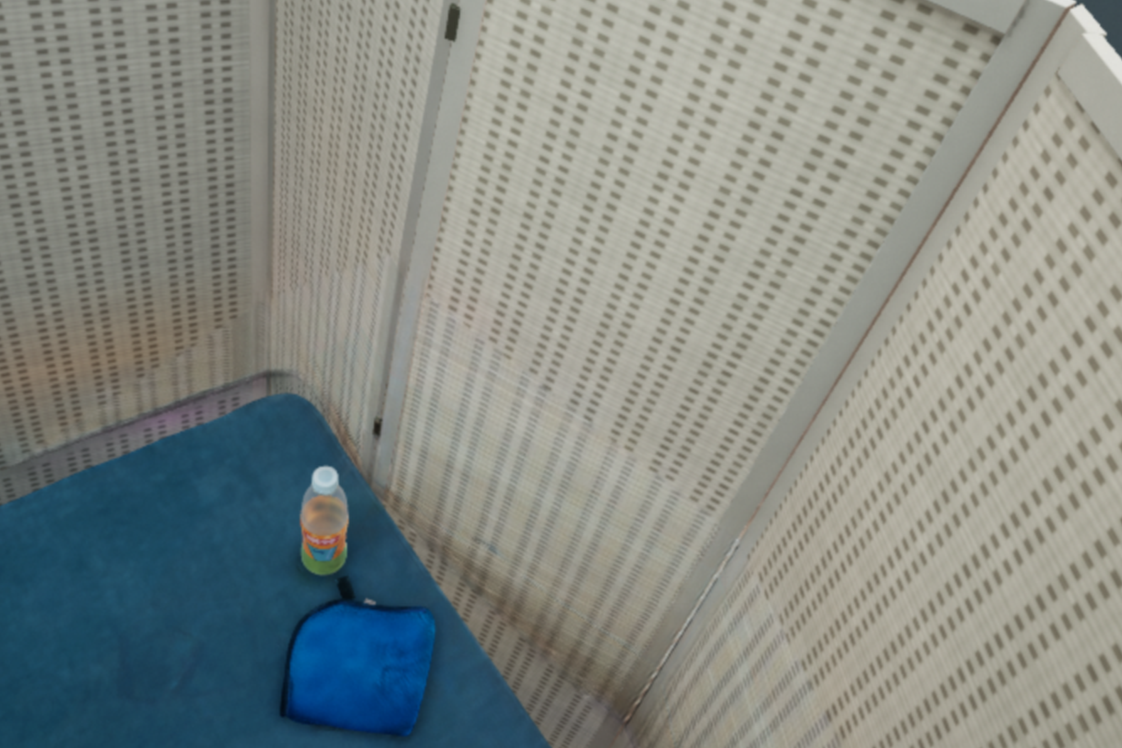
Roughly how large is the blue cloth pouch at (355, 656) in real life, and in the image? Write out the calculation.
Physical span ~ 17.6 cm
Endpoints: (290, 643), (429, 671)
Span in pixels = sqrt((429 - 290)**2 + (671 - 643)**2) = 142 px
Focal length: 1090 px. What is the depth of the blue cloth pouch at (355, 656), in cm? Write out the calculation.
Depth = focal length * physical span / span in pixels = 1090 * 17.6 / 142 = 135.1 cm
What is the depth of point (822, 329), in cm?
105.2
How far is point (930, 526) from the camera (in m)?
0.918
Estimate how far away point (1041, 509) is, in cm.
78.6
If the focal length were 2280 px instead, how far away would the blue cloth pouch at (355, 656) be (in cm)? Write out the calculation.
Depth = focal length * physical span / span in pixels = 2280 * 17.6 / 142 = 282.6 cm
